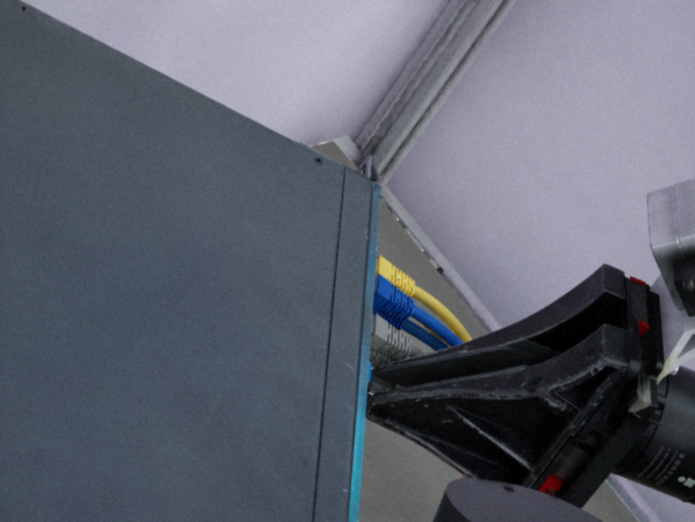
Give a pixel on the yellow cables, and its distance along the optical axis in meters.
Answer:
[449,319], 1.001 meters

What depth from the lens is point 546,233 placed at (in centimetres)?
148.1

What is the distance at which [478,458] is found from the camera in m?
0.945

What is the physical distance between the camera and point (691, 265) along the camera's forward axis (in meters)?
0.862

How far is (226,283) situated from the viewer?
2.916ft

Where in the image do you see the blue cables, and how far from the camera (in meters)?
(423, 315), 0.978 meters

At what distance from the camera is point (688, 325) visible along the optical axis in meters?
0.884

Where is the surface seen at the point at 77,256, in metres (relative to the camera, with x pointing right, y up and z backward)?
(-0.110, 0.002, -0.849)

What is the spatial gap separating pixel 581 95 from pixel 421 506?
0.319m

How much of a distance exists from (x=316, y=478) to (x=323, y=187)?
0.599ft

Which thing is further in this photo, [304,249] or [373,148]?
[373,148]

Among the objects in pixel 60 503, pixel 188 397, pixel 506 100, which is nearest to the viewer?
pixel 60 503

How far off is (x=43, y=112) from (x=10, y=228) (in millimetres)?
79

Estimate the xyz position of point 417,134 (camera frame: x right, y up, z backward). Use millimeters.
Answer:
(52, 93, -1530)

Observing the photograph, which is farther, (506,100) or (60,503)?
(506,100)

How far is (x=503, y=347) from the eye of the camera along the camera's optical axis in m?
0.930

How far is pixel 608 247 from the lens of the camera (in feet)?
4.747

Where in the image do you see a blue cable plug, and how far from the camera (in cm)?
(402, 309), 97.3 cm

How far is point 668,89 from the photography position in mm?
1385

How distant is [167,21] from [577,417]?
446 mm
